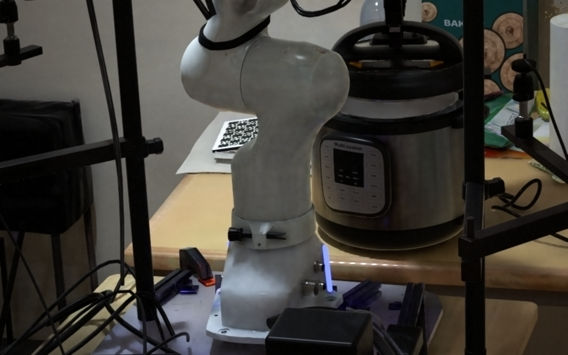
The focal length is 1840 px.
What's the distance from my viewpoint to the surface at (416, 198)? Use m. About 2.97 metres
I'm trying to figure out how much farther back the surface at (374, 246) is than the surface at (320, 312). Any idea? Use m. About 0.61 metres
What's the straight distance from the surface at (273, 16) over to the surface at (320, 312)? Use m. About 1.54 metres
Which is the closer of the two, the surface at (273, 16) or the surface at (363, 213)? The surface at (363, 213)
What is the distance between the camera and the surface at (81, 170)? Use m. About 3.96 metres
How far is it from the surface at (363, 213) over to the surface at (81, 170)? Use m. About 1.13 metres
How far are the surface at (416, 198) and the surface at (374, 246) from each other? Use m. About 0.11 metres
